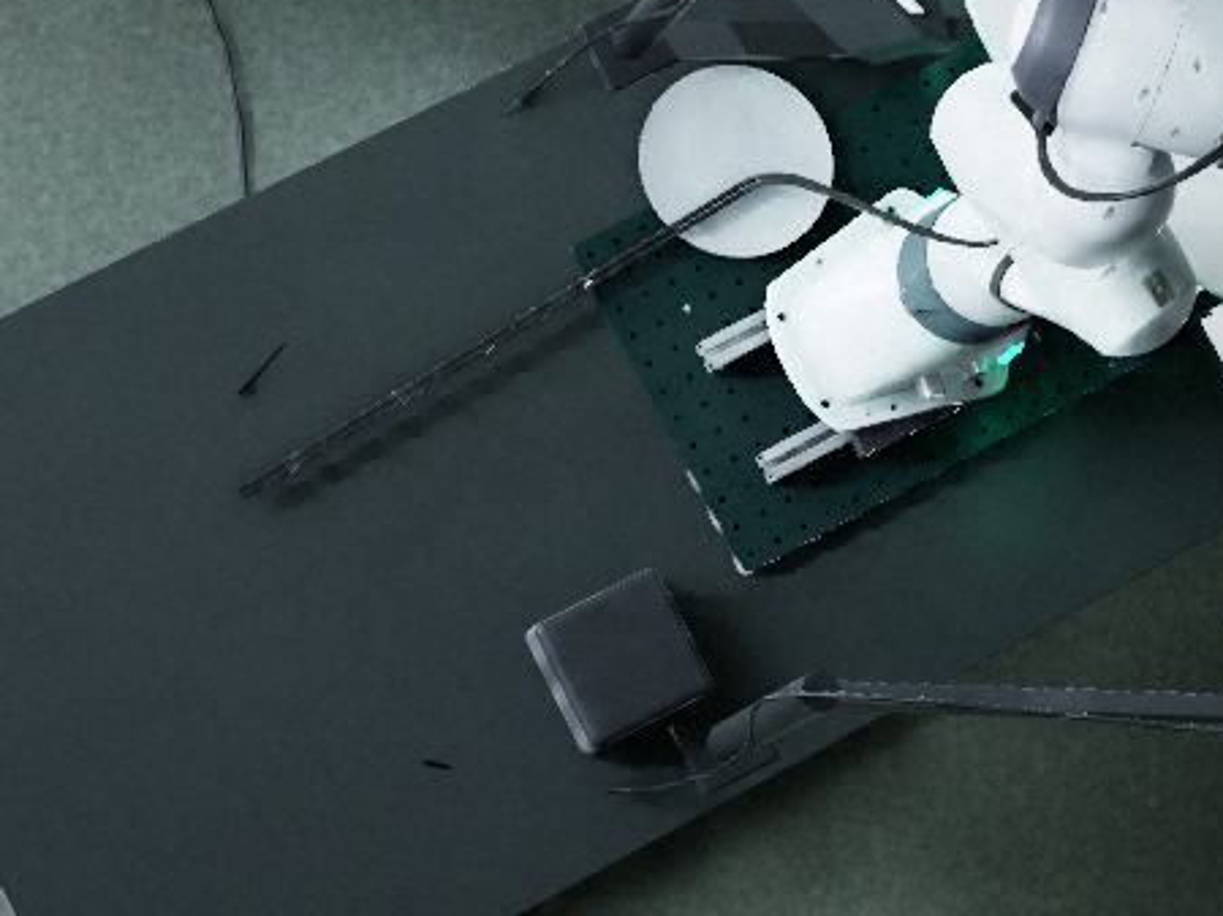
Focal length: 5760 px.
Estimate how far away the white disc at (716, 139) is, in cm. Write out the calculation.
Physical size: about 15.8 cm
Edges: (638, 158), (817, 115)
Size in pixels = sqrt((817 - 638)^2 + (158 - 115)^2) = 184 px
Depth = focal length * physical size / size in pixels = 5760 * 15.8 / 184 = 494.6 cm
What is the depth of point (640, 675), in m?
4.64
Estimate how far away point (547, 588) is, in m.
4.69
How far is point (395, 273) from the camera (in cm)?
471.3
